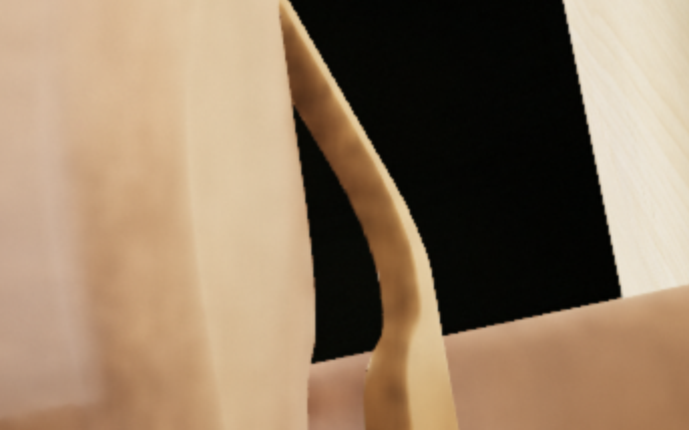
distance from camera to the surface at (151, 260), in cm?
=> 9.7 centimetres
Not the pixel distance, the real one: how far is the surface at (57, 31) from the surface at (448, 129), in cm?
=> 154.8 centimetres
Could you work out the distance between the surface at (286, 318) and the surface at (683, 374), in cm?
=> 11.4 centimetres
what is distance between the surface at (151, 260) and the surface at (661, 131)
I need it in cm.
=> 33.5 centimetres
